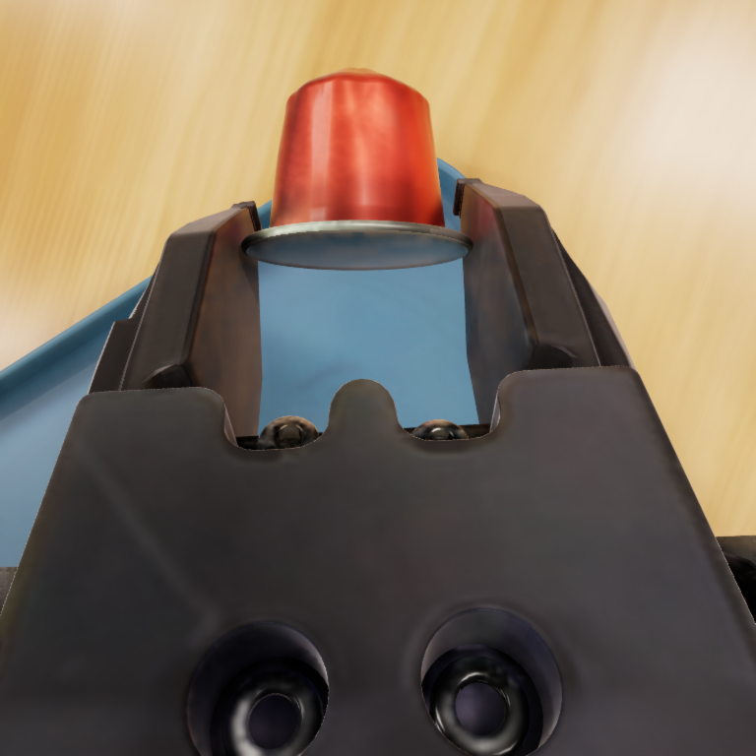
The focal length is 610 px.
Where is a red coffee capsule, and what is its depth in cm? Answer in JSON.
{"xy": [342, 156], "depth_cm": 8.6}
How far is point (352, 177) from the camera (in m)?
0.086
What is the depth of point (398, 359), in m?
0.197
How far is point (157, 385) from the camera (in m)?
0.065
